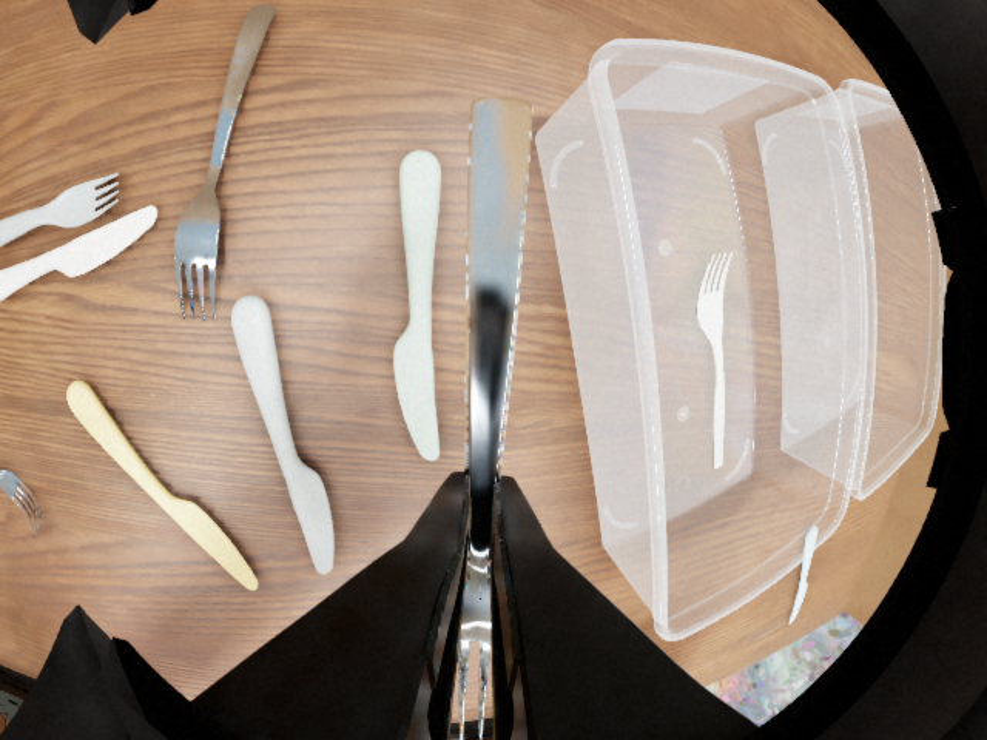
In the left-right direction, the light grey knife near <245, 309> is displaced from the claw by 127 mm left.
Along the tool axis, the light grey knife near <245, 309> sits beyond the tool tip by 117 mm.
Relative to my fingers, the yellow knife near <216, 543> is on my left.
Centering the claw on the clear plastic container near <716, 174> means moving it 157 mm right and 71 mm up.
